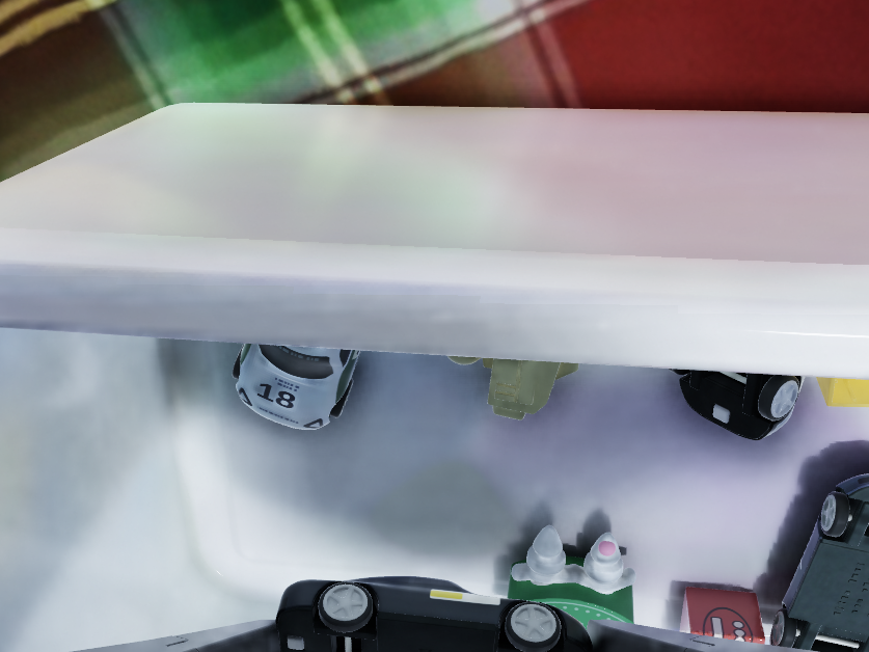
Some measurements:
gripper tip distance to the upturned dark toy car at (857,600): 4 inches.
